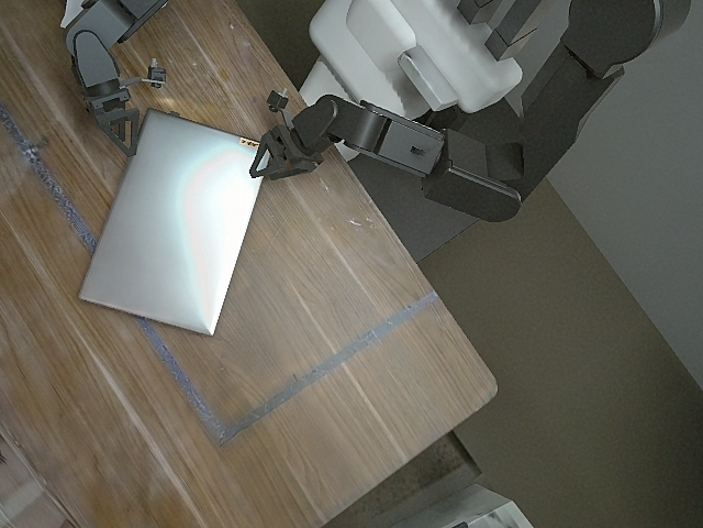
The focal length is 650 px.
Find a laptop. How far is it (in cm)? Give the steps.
Position in the image: (185, 186)
Edge pixels: (145, 317), (206, 124)
Size in the image = sqrt((206 - 145)^2 + (317 - 124)^2) = 202 px
Physical size ≈ 36.5 cm
Distance from the camera = focal length * physical size / size in the image = 650 * 36.5 / 202 = 117.5 cm
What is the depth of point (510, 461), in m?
2.055
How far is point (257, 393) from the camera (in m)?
1.143
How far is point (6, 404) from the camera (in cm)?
108.4
